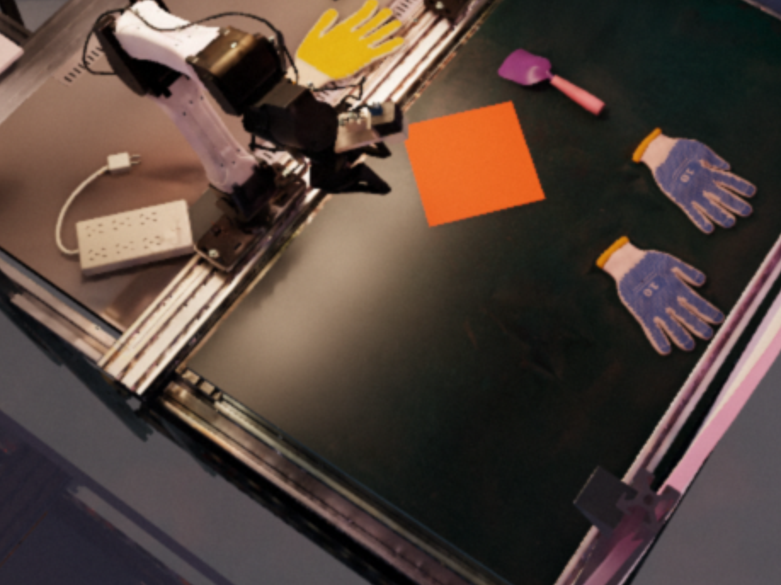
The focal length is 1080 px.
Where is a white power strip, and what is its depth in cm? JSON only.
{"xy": [118, 235], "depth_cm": 170.9}
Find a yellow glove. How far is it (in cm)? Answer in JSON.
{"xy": [354, 55], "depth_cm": 188.9}
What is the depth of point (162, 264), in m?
1.722
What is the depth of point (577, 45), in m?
1.929
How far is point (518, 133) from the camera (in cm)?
184.6
